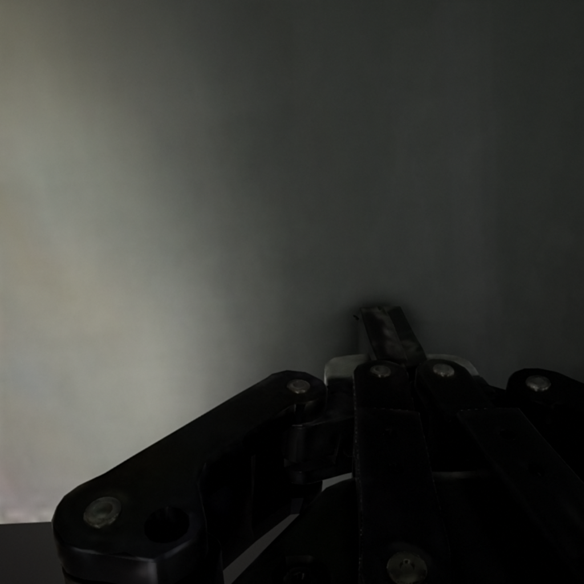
(1) Okay, how far behind the spot at (405, 547) does the spot at (502, 367) sit? Use m. Format: JSON
Solution: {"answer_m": 0.105}
(2) Estimate how far the spot at (405, 547) lies from the spot at (526, 396) in the physical scene. Use m. Format: JSON
Solution: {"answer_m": 0.056}
(3) Say the depth of the spot at (129, 76). Use m. Format: JSON
Solution: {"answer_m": 0.150}
(4) Checking: how far is the spot at (274, 144) from my camera right now? Use m. Format: JSON
Solution: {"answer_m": 0.157}
